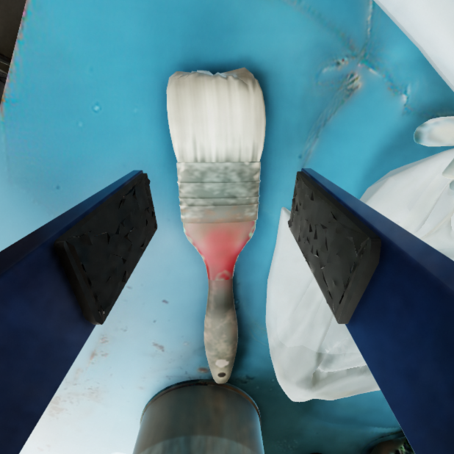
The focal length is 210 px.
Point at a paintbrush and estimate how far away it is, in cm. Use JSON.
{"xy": [225, 201], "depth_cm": 11.2}
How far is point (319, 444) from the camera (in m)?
0.207
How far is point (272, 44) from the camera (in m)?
0.100
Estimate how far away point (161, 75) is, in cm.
10.1
